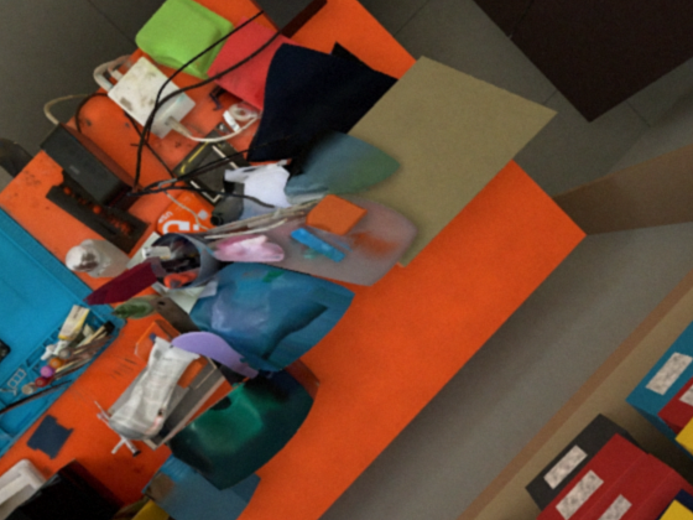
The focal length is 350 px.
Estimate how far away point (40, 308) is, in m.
0.616
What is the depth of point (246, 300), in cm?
52.1
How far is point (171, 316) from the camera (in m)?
0.536
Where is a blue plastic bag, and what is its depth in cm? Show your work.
Position in the image: (256, 299)
Opposite edges: (217, 273), (321, 340)
Span in pixels = sqrt((321 - 217)^2 + (340 - 273)^2) = 124 px
Physical span: about 19.0 cm
Depth = focal length * physical span / span in pixels = 350 * 19.0 / 124 = 53.6 cm
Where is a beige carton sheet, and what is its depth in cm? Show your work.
Position in the image: (443, 107)
Opposite edges: (383, 95), (480, 190)
Span in pixels = sqrt((480 - 383)^2 + (190 - 95)^2) = 136 px
Physical span: about 21.2 cm
Depth = focal length * physical span / span in pixels = 350 * 21.2 / 136 = 54.6 cm
